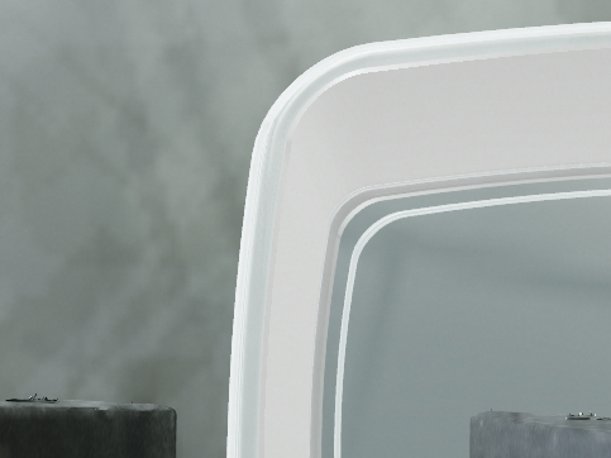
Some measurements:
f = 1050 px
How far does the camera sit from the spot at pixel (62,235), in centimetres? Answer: It's 26 cm away.
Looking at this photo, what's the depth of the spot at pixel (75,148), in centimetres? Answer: 26 cm.
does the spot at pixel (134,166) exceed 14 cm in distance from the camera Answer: yes
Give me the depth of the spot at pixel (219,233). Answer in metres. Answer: The camera is 0.26 m from the spot at pixel (219,233).
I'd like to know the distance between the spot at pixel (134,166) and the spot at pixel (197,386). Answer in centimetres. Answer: Just about 6 cm.
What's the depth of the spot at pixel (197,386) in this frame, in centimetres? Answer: The depth is 25 cm.
